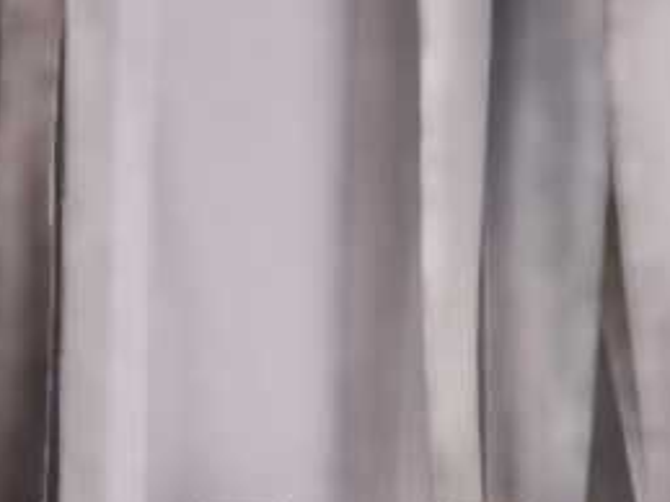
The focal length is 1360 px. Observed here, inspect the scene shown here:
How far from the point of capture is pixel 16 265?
14.9 cm

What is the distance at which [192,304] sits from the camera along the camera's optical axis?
0.12 metres

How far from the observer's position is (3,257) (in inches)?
5.87

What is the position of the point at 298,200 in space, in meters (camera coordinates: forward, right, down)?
(0.131, -0.003, -0.005)

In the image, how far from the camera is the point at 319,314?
0.450ft

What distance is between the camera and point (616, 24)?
4.92 inches

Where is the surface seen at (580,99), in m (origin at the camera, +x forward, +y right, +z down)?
(0.127, 0.023, -0.014)

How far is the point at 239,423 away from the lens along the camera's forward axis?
12.4 cm

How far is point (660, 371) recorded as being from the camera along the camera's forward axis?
0.13 m

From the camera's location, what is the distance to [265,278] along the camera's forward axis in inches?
4.96

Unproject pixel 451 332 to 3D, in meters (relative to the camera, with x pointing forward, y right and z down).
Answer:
(0.124, 0.011, 0.007)

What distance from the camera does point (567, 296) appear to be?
12.9 cm
